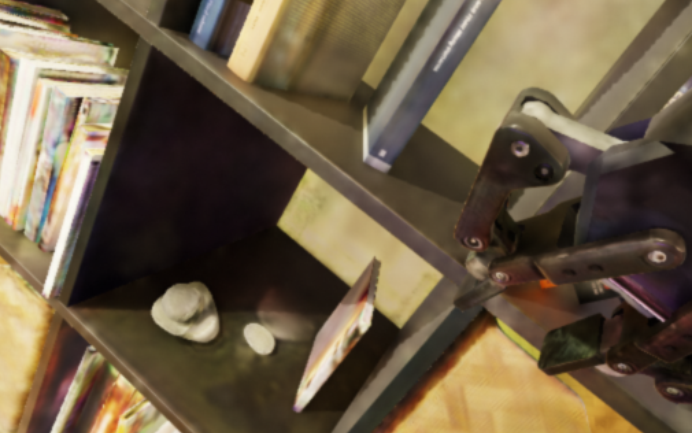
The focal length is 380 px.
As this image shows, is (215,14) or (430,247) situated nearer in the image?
(430,247)

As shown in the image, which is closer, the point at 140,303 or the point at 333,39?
the point at 333,39

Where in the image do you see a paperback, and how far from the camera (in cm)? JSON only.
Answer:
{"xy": [322, 359], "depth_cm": 51.2}

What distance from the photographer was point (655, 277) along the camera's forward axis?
0.342 feet

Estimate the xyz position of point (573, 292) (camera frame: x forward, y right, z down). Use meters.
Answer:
(0.340, 0.223, 0.073)

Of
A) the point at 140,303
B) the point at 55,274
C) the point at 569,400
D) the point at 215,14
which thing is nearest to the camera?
the point at 569,400

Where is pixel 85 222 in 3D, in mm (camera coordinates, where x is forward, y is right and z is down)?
(454, -266, 5)

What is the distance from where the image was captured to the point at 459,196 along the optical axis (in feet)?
1.322

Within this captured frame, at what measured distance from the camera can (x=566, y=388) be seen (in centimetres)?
25.6

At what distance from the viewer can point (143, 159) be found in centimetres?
43.7

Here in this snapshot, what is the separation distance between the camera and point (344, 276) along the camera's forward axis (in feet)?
2.666

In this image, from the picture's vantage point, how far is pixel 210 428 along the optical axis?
46.5cm

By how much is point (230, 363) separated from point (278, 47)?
15.87 inches

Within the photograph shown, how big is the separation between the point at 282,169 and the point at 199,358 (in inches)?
12.57

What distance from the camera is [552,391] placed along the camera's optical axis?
0.261 metres

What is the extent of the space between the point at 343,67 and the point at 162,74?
6.85 inches

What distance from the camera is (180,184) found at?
50.9 cm

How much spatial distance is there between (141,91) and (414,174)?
10.34 inches
